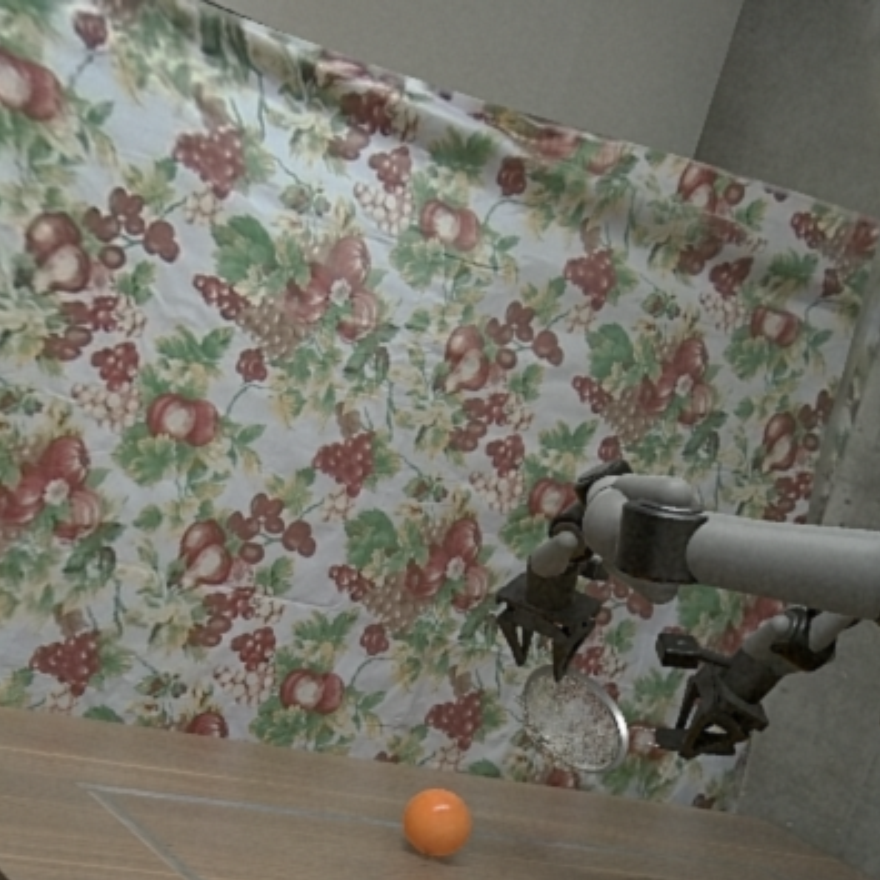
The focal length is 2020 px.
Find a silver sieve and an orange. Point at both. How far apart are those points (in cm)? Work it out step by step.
Silver sieve: at (667, 743), depth ≈ 229.8 cm
Orange: at (423, 825), depth ≈ 225.5 cm
Difference across the image ≈ 29.7 cm
Depth difference = 229.8 - 225.5 = 4.3 cm
Total distance = √(difference across the image² + depth difference²) = √(29.7² + 4.3²) = 30.0 cm
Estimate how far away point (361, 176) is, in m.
2.429
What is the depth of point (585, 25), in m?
3.289
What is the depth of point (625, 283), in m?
2.681
